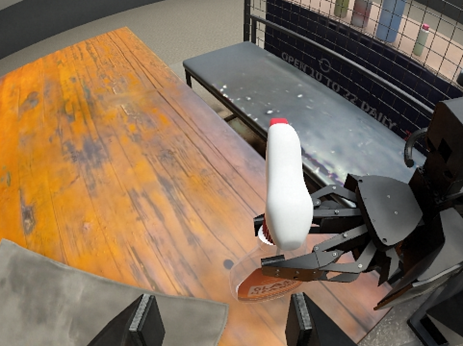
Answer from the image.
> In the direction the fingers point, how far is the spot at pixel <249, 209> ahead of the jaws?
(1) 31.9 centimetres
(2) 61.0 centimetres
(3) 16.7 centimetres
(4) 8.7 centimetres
1
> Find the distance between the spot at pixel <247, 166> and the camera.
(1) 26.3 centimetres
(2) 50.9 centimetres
2
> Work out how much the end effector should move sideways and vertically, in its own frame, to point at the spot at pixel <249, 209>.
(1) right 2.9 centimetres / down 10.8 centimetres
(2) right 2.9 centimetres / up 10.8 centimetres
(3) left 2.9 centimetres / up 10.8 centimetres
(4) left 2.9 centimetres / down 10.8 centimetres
1
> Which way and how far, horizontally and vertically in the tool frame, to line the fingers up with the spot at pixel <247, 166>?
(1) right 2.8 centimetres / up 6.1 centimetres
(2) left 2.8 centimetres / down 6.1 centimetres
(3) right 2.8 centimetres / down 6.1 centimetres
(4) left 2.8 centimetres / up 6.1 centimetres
3
